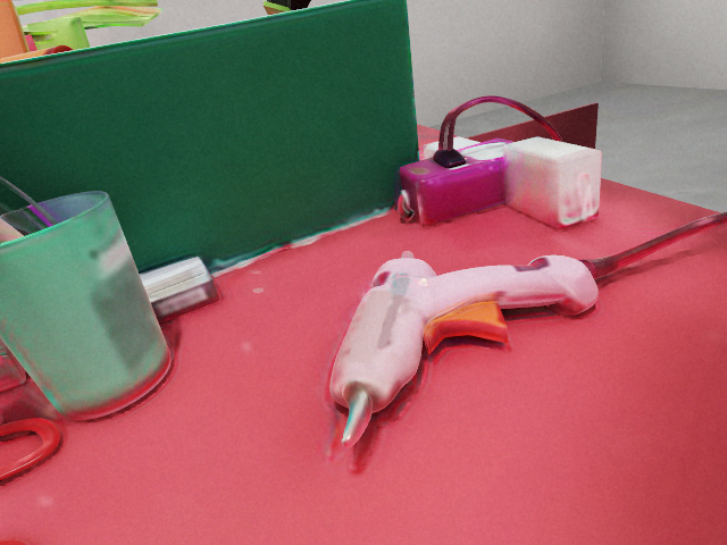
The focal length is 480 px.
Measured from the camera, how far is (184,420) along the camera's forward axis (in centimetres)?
21.3

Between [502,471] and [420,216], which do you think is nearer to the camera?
[502,471]

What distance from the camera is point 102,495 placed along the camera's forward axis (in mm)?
184

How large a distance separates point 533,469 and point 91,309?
183mm

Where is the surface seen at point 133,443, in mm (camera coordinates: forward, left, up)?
(206, 98, -73)

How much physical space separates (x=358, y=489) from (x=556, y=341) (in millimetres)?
110

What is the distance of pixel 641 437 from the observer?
0.16 metres

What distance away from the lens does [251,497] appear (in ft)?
0.56

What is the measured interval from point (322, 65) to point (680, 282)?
0.24 m

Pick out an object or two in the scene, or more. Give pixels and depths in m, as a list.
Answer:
- small box [181,293]: 0.293 m
- white charger [569,194]: 0.297 m
- purple power strip [479,182]: 0.345 m
- red cable [595,266]: 0.233 m
- green cup holder [80,310]: 0.200 m
- slim box [161,278]: 0.300 m

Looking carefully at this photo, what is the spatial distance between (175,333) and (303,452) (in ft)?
0.44

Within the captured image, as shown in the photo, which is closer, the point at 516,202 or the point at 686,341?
the point at 686,341

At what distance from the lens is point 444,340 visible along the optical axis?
0.755 ft

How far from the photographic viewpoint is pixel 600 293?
0.24 m

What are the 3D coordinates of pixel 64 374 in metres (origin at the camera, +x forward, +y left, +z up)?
(0.208, 0.129, -0.044)

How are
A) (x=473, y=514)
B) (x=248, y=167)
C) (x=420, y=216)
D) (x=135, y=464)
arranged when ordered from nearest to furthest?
(x=473, y=514) → (x=135, y=464) → (x=248, y=167) → (x=420, y=216)

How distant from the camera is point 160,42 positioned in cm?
27.0

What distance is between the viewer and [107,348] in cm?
21.1
